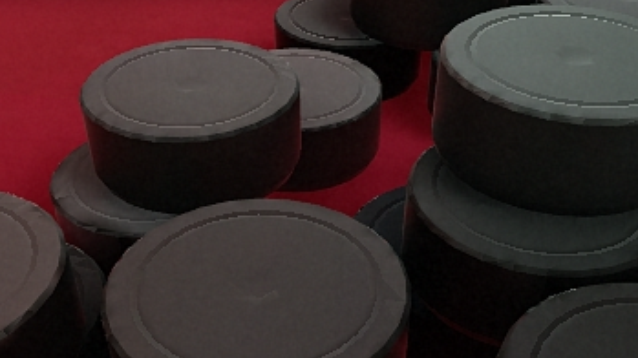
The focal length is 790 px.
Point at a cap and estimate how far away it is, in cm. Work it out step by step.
Position in the image: (293, 300)
Opposite edges: (108, 339), (407, 339)
Span in pixels = 407 - 108 = 299 px
Physical span ≈ 3.1 cm
Distance = focal length · physical span / span in pixels = 790 · 3.1 / 299 = 8.2 cm
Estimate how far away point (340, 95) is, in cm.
15.1
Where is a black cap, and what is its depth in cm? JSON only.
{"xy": [567, 126], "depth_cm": 9.0}
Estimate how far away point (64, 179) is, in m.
0.129
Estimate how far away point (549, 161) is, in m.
0.094
